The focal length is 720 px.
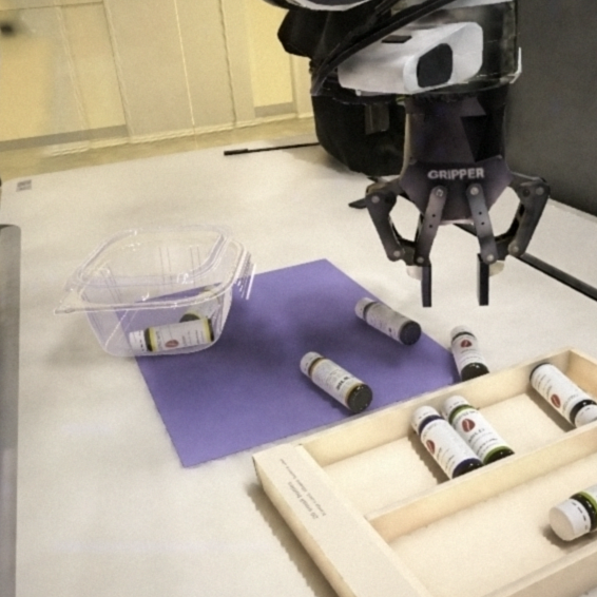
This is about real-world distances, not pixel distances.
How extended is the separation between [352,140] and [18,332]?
67.9cm

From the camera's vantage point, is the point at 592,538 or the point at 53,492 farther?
the point at 53,492

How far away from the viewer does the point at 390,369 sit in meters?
0.634

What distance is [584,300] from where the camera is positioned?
729 millimetres

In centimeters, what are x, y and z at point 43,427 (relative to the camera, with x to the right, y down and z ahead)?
(-21.1, 10.7, 60.2)

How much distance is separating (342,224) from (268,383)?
16.93 inches

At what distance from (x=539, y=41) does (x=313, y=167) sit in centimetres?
45.5

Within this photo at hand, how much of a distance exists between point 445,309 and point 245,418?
0.858 feet

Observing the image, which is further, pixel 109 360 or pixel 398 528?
pixel 109 360

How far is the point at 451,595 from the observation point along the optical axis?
1.317 feet

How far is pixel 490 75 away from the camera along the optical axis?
47.8cm

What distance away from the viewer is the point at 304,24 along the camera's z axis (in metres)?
1.306

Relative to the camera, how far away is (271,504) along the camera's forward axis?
488mm

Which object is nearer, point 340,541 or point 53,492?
point 340,541

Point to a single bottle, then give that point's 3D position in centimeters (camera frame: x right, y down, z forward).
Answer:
(561,398), at (19.7, 7.4, 53.5)

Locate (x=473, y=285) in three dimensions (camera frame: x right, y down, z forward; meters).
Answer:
(0.191, -0.014, 0.786)

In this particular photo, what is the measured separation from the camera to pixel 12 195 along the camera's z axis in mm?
1315

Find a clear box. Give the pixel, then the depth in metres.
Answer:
[161,290], 0.824 metres

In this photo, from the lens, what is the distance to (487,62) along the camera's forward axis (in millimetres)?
474
